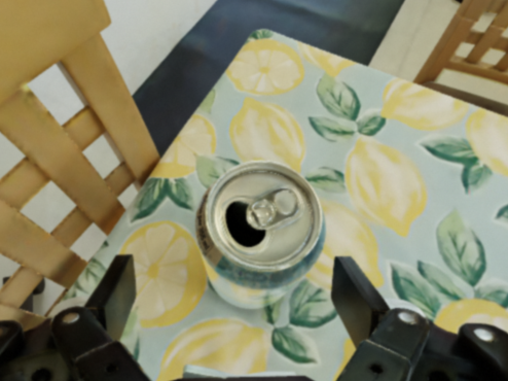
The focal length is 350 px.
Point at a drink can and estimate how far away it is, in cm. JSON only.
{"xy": [266, 236], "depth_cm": 16.0}
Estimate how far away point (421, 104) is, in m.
0.332
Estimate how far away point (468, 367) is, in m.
0.095
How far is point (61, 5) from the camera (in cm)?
19.9
